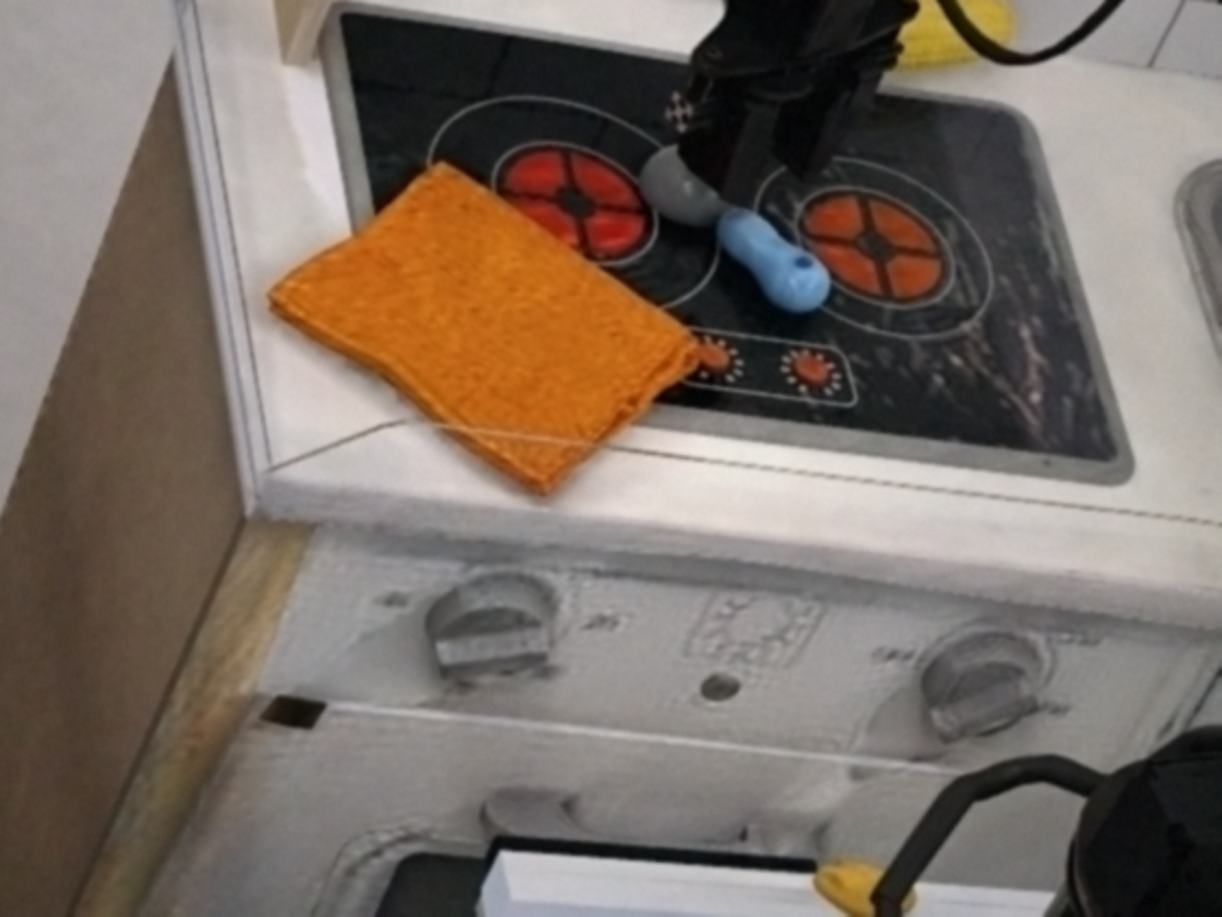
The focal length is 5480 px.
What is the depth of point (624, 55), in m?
1.96
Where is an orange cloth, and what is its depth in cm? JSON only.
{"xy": [526, 308], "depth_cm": 182.7}
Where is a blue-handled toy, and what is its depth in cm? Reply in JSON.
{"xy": [787, 275], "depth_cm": 187.2}
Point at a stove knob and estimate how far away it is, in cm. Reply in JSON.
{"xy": [1003, 678], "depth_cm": 187.1}
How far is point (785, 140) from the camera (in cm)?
186.7
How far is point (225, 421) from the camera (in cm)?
186.6
